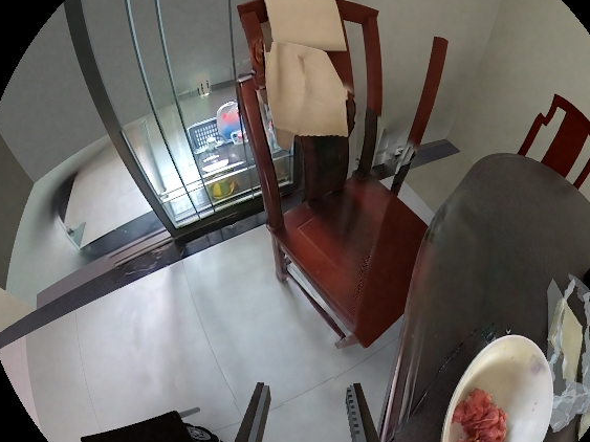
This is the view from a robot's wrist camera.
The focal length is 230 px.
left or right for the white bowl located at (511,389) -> right
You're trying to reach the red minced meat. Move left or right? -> right
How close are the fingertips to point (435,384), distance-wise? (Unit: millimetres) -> 177
